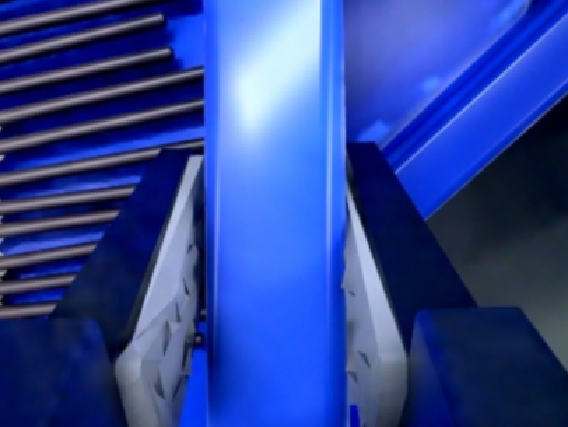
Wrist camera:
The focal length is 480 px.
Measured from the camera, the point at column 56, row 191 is 3.9 inches away.
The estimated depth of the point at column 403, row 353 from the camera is 1.5 inches.
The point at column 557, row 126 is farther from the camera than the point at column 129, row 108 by 31.4 inches.
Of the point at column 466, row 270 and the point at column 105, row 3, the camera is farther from the point at column 466, row 270.
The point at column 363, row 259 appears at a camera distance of 1.8 inches.
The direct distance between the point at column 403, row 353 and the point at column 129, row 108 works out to 3.1 inches.
